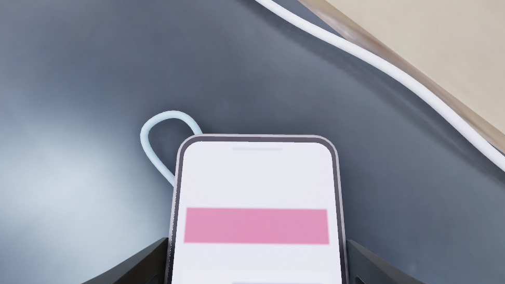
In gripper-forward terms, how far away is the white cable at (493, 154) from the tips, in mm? 51
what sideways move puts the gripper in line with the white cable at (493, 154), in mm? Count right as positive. 137
